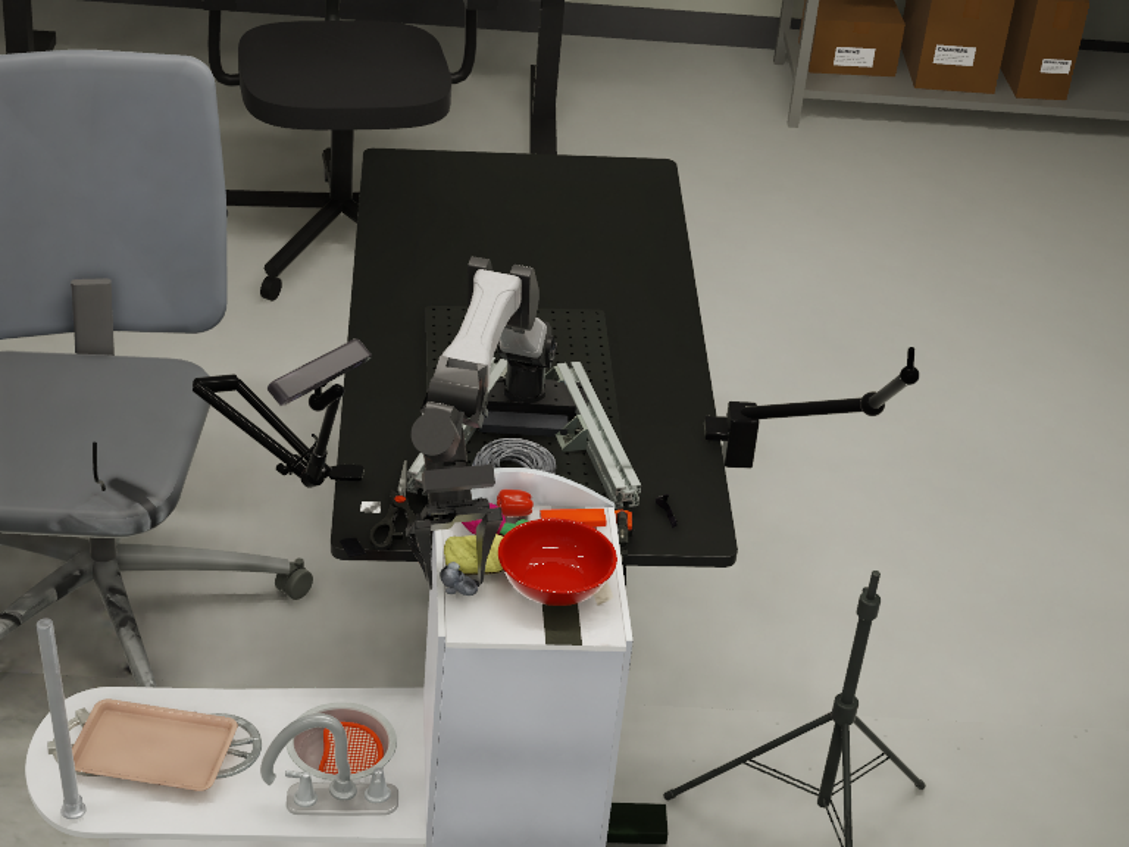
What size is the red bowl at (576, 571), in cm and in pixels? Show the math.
Real size ≈ 15.7 cm
Opposite edges: (499, 561), (617, 561)
Apparent size = 617 − 499 = 118 px
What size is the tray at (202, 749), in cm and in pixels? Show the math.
Real size ≈ 21.6 cm
Opposite edges: (79, 732), (224, 756)
Apparent size = √((224 − 79)² + (756 − 732)²) = 147 px
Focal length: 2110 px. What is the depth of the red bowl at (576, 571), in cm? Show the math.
Distance from the camera = focal length × real size ÷ apparent size = 2110 × 15.7 ÷ 118 = 280.7 cm
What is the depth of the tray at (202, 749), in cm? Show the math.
Distance from the camera = focal length × real size ÷ apparent size = 2110 × 21.6 ÷ 147 = 310.0 cm
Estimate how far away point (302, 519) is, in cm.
423.5
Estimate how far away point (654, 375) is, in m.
3.492
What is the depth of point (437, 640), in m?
2.767
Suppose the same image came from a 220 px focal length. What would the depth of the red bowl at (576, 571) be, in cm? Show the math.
Distance from the camera = focal length × real size ÷ apparent size = 220 × 15.7 ÷ 118 = 29.3 cm
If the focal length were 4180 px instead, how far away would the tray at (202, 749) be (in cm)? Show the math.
Distance from the camera = focal length × real size ÷ apparent size = 4180 × 21.6 ÷ 147 = 614.2 cm
